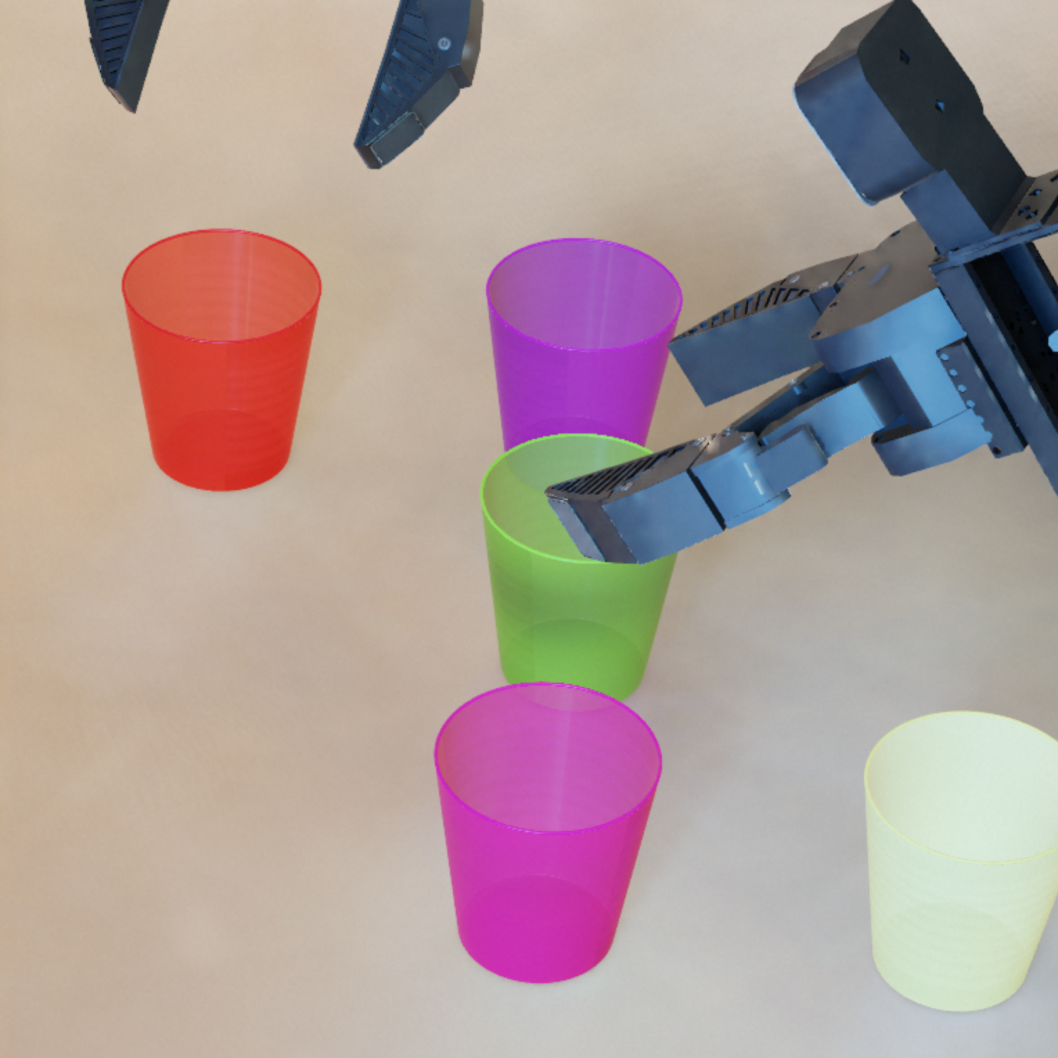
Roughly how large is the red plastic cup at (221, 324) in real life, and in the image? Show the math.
Actual span ≈ 10.4 cm
Edge pixels: (221, 228), (221, 491)
Apparent span = 491 - 228 = 263 px
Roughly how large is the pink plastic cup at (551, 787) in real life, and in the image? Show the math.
Actual span ≈ 10.2 cm
Edge pixels: (537, 681), (578, 976)
Apparent span = √((578 - 537)² + (976 - 681)²) = 298 px
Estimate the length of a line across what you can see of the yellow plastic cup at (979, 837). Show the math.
Actual span ≈ 10.2 cm
Edge pixels: (974, 712), (987, 1008)
Apparent span = √((987 - 974)² + (1008 - 712)²) = 296 px
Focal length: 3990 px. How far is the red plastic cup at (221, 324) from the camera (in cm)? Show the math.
Distance from the camera = focal length × actual span / apparent span = 3990 × 10.4 / 263 = 157.8 cm
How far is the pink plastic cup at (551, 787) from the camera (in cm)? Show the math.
Distance from the camera = focal length × actual span / apparent span = 3990 × 10.2 / 298 = 136.6 cm
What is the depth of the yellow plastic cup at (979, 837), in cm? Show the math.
Distance from the camera = focal length × actual span / apparent span = 3990 × 10.2 / 296 = 137.5 cm
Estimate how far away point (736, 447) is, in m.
1.277
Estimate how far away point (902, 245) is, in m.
1.316
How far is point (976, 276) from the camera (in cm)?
125.0
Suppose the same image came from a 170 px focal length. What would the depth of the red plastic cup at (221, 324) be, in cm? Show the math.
Distance from the camera = focal length × actual span / apparent span = 170 × 10.4 / 263 = 6.7 cm
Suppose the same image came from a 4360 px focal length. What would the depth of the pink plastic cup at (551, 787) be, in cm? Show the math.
Distance from the camera = focal length × actual span / apparent span = 4360 × 10.2 / 298 = 149.2 cm
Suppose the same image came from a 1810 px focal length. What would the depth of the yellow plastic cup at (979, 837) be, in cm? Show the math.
Distance from the camera = focal length × actual span / apparent span = 1810 × 10.2 / 296 = 62.4 cm
